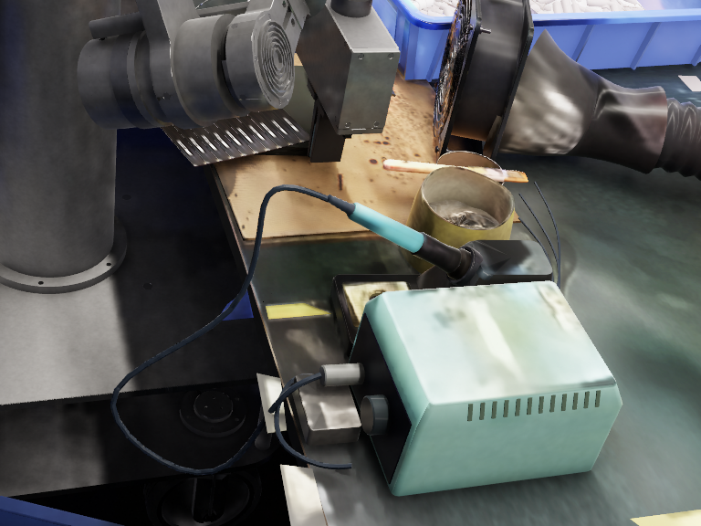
* **measured depth of the teal soldering station at pixel 533,393:** 29 in.
* **measured depth of the black fume fan at pixel 483,58:** 40 in.
* **measured depth of pixel 98,342:** 50 in.
* **measured depth of pixel 384,67:** 36 in.
